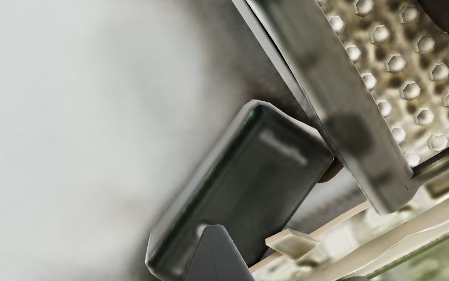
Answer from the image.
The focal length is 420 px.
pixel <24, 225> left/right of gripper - Left.
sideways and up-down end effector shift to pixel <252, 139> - 0.6in to the right, then 0.3in up.
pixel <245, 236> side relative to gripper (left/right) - Right.
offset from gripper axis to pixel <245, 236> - 0.5in to the right, then 1.1in down.
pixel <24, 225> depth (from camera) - 6.7in.
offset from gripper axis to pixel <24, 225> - 3.0in to the left, then 1.5in down.
